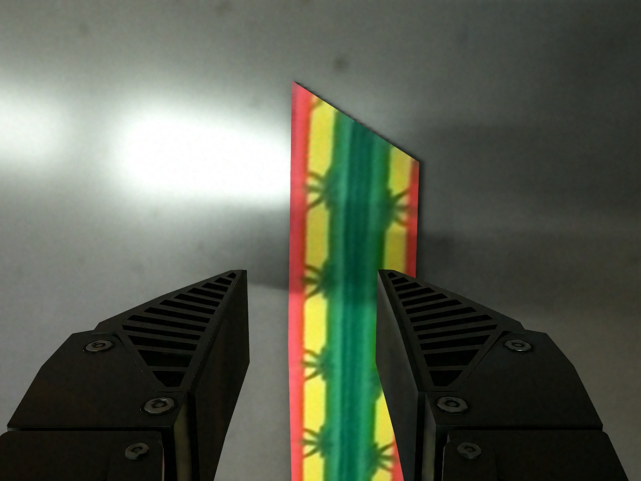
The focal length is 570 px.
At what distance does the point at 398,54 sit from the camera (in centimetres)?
19.2

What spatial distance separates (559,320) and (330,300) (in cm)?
8.6

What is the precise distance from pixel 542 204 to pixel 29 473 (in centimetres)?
18.1

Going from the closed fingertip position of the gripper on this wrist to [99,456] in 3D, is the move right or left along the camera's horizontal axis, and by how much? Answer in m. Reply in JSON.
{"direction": "left", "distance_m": 0.027}

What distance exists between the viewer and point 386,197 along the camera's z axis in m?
0.200

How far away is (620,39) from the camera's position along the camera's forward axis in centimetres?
19.0

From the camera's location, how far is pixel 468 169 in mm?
201

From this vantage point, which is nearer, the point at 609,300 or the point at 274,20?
the point at 274,20

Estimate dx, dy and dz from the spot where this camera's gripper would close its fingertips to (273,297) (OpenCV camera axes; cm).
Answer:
(-1.5, 0.0, 5.5)

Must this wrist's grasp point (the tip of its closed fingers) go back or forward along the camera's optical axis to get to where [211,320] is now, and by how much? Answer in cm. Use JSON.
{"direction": "back", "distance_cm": 3.7}

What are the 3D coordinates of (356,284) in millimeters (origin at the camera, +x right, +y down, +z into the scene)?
(13, 16, 208)

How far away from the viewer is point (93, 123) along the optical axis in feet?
0.647

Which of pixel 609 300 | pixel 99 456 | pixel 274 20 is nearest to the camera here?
pixel 99 456

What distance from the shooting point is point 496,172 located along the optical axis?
20.1 cm

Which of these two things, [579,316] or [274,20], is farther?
[579,316]

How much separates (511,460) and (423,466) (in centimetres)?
2.2

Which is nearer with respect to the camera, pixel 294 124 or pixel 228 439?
pixel 294 124

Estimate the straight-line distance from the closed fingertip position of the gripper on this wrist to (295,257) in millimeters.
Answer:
52

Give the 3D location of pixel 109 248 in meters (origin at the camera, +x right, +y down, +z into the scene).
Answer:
(-0.077, 0.003, 0.208)

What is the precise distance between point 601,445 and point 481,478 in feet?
0.066

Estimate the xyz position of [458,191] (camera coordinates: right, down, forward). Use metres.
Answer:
(0.049, -0.017, 0.202)

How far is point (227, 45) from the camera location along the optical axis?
19.1 cm

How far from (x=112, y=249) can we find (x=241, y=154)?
5.9 cm

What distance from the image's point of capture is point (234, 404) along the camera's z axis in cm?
13.3

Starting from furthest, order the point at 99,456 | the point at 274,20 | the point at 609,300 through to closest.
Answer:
the point at 609,300 > the point at 274,20 > the point at 99,456

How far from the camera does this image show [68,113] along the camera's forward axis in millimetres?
196

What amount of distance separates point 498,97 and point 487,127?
0.034 feet
